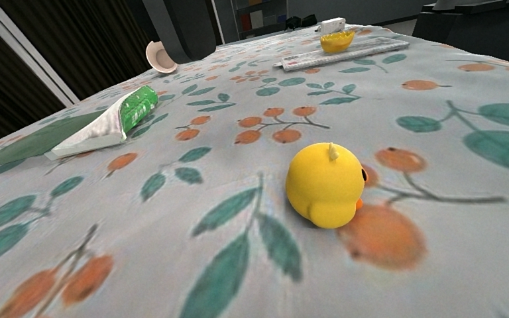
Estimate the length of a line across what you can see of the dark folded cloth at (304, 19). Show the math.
Physical span ≈ 12.1 cm
Edge pixels: (285, 25), (315, 17)
Apparent span = √((315 - 285)² + (25 - 17)²) = 31 px
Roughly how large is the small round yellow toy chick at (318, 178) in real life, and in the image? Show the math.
Physical span ≈ 3.5 cm
Edge pixels: (292, 160), (361, 207)
Apparent span = √((361 - 292)² + (207 - 160)²) = 83 px
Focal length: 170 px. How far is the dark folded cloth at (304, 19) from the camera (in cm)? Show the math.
Depth = focal length · physical span / apparent span = 170 · 12.1 / 31 = 66.4 cm
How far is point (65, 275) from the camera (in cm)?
7.8
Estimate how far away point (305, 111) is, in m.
0.154
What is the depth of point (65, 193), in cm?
13.0
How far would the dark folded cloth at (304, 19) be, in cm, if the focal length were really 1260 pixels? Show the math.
Depth = focal length · physical span / apparent span = 1260 · 12.1 / 31 = 491.8 cm
